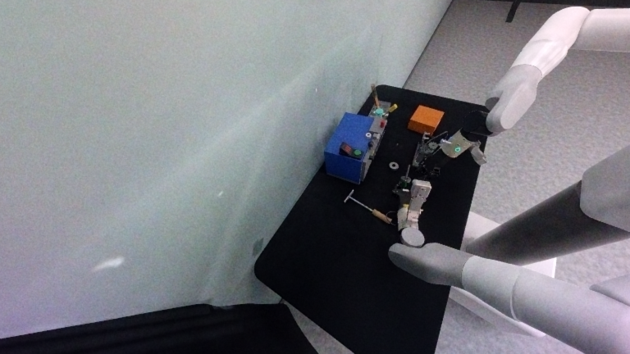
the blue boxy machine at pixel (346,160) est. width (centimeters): 18.3
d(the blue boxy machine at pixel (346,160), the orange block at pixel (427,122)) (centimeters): 47.0
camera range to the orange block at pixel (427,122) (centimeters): 90.7
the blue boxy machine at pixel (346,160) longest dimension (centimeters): 28.0
